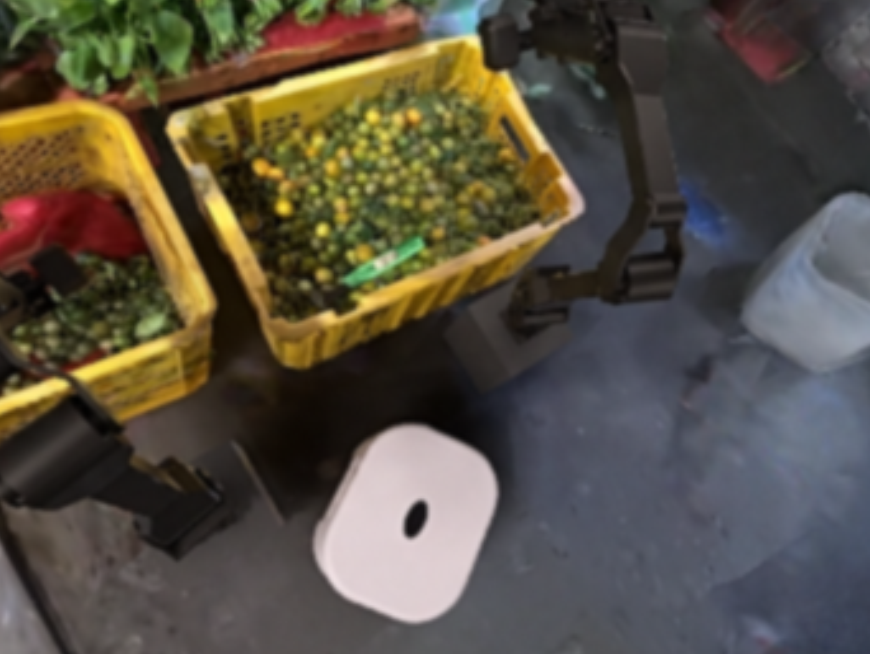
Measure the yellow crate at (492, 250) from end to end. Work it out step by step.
Actual size ≈ 52.9 cm
Edge pixels: (221, 250), (526, 111)
Size in the image = √((526 - 221)² + (250 - 111)²) = 335 px
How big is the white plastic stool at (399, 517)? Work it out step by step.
Actual size ≈ 24.9 cm
Edge pixels: (338, 487), (477, 557)
Size in the image = √((477 - 338)² + (557 - 487)²) = 156 px
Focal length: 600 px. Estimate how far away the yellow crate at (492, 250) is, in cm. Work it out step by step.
Depth = focal length · actual size / size in the image = 600 · 52.9 / 335 = 94.7 cm
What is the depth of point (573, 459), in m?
1.166
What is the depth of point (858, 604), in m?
1.257
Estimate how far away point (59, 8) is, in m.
0.711
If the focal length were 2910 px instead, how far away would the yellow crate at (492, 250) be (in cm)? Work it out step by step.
Depth = focal length · actual size / size in the image = 2910 · 52.9 / 335 = 459.5 cm
